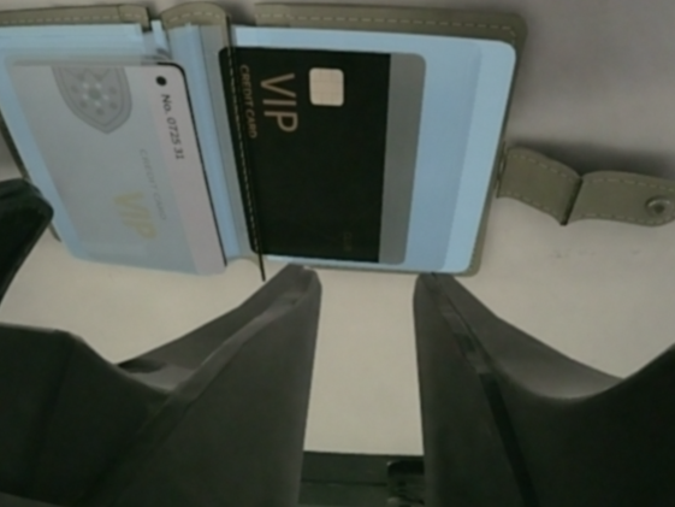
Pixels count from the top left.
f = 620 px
[INFO] the spot at 292,422/the card holder located at 111,146 closer to camera: the spot at 292,422
[INFO] the spot at 425,459/the silver vip card located at 201,233 closer to camera: the spot at 425,459
[INFO] the spot at 588,47/the black vip card located at 329,142 closer to camera: the spot at 588,47
[INFO] the spot at 256,413/the spot at 366,87 closer to camera: the spot at 256,413
[INFO] the spot at 516,149/the spot at 305,252 closer to camera: the spot at 516,149
[INFO] the silver vip card located at 201,233 to the card holder located at 111,146 dist: 42 millimetres
[INFO] the spot at 516,149 / the black vip card located at 329,142 distance: 54 millimetres
